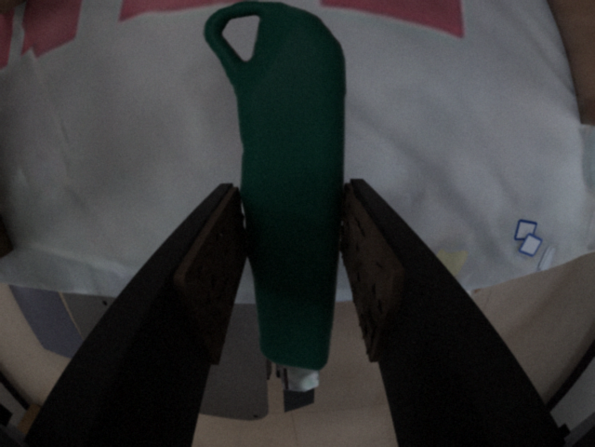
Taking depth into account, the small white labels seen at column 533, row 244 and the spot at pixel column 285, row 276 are 21.0 cm apart.
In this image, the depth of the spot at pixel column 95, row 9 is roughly 9.2 cm.
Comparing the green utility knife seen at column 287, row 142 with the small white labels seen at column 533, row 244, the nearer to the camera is the green utility knife.
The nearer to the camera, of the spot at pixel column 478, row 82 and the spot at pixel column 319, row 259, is the spot at pixel column 319, row 259.
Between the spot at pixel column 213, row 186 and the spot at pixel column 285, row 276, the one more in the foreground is the spot at pixel column 285, row 276.
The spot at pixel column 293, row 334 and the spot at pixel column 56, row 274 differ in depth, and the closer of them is the spot at pixel column 293, row 334.
